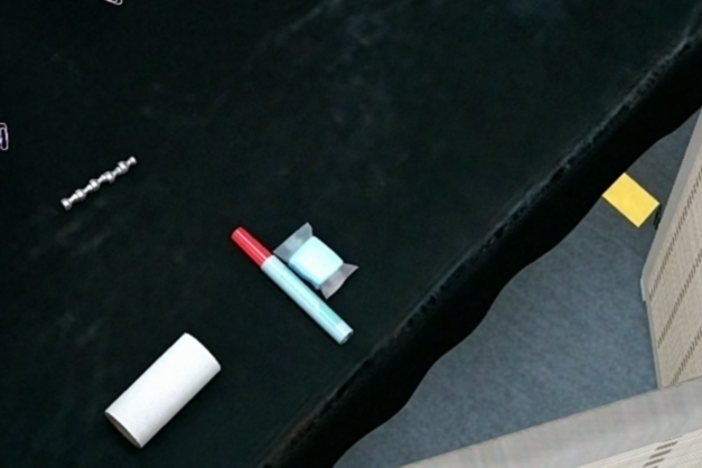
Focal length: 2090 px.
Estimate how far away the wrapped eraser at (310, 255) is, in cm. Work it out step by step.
Actual size ≈ 6.6 cm
Edges: (289, 237), (342, 283)
Apparent size = √((342 − 289)² + (283 − 237)²) = 70 px
Distance = focal length × actual size / apparent size = 2090 × 6.6 / 70 = 197.1 cm
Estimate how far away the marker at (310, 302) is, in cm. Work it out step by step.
Actual size ≈ 10.7 cm
Edges: (265, 259), (348, 338)
Apparent size = √((348 − 265)² + (338 − 259)²) = 115 px
Distance = focal length × actual size / apparent size = 2090 × 10.7 / 115 = 194.5 cm
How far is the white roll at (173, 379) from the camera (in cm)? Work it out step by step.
Actual size ≈ 10.9 cm
Edges: (120, 432), (205, 348)
Apparent size = √((205 − 120)² + (432 − 348)²) = 120 px
Distance = focal length × actual size / apparent size = 2090 × 10.9 / 120 = 189.8 cm
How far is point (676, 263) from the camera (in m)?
2.44
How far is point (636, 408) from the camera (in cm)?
92.2
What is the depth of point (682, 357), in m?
2.46
